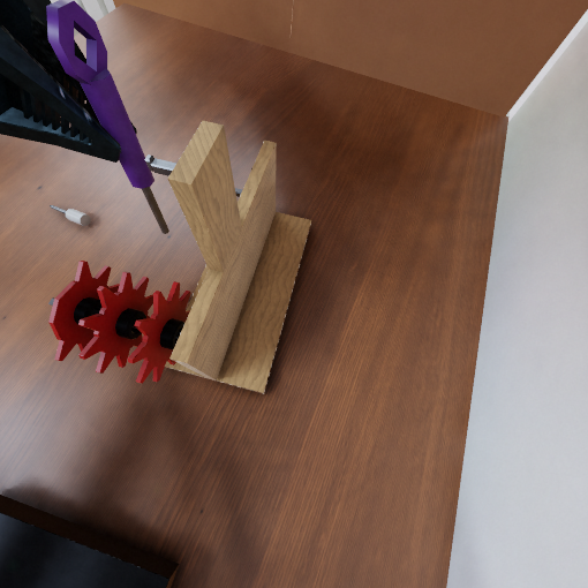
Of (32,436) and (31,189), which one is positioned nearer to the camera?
(32,436)

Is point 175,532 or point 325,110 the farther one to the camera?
point 325,110

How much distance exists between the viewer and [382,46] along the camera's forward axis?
18.74 inches

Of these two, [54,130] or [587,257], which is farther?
[587,257]

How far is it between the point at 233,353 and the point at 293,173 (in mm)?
278

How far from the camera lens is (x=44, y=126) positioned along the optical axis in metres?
0.164

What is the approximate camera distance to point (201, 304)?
0.182 metres

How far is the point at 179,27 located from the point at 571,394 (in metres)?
0.821

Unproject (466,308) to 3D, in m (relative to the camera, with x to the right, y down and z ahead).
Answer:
(0.206, 0.021, 0.316)

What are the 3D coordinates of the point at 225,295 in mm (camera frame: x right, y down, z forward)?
(-57, 4, 212)

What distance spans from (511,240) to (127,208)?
19.17 inches

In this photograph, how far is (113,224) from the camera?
1.091 ft

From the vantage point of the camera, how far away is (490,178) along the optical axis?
418mm

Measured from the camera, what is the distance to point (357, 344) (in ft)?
0.941

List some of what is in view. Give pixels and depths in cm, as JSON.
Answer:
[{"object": "rack", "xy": [245, 274], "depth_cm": 26.1}, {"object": "wheel", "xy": [110, 340], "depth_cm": 19.3}]

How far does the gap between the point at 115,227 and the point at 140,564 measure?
1.123 feet

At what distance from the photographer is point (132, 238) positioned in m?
0.326

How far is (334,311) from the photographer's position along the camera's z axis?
0.302 meters
